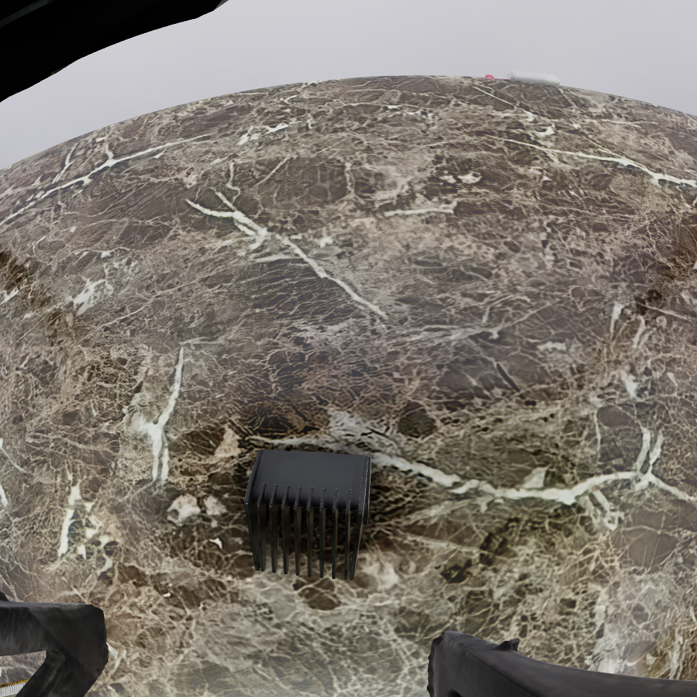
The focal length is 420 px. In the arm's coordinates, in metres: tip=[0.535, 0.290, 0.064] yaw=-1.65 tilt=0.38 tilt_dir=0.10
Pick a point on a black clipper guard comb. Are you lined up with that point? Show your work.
Black clipper guard comb: at (315, 477)
Where the gripper would land: (314, 612)
Error right in the picture ~ 0.002 m
Error up in the picture ~ 0.055 m
Picture right, in the arm's axes = (cos(yaw), sin(yaw)) = (cos(-1.65), sin(-1.65)) = (-0.079, -0.997)
Picture up, in the arm's axes = (-sin(yaw), cos(yaw)) = (0.997, -0.079)
Move = error right * picture right + error up * picture up = 0.002 * (-0.079, -0.997) + 0.055 * (0.997, -0.079) = (0.055, -0.006) m
Goal = tip + move = (0.535, 0.290) + (0.055, -0.006) = (0.590, 0.284) m
Length of the move = sqrt(0.055**2 + (-0.006)**2) = 0.055 m
Lined up (within 0.02 m)? 0.055 >= 0.02, so no
